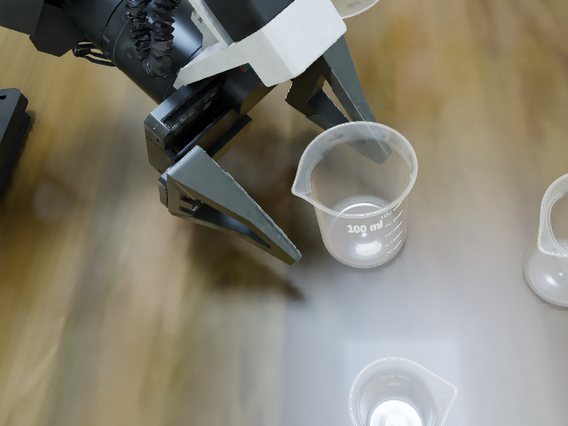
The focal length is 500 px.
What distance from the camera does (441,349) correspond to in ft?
0.882

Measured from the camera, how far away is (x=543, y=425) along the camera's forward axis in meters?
0.242

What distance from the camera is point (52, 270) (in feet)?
1.123

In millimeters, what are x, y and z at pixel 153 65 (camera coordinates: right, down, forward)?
(-58, -66, 226)

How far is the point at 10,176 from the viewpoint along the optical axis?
39.7 centimetres

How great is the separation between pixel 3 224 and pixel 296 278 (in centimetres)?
22.6

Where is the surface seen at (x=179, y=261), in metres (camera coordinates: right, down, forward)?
(-0.068, 0.031, 0.327)

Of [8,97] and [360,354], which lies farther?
[8,97]

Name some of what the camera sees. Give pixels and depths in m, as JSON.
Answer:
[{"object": "clear glass beaker", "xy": [369, 224], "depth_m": 0.253}]

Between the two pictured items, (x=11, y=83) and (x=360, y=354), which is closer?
(x=360, y=354)

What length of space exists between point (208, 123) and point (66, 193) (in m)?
0.153

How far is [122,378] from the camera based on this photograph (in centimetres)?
29.4

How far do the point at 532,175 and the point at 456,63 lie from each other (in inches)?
4.25

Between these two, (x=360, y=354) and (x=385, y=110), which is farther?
(x=385, y=110)

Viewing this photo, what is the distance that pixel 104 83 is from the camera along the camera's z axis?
1.422 feet

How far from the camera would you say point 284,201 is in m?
0.336

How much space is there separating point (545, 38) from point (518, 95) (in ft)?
0.195

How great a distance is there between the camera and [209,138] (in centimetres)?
27.2
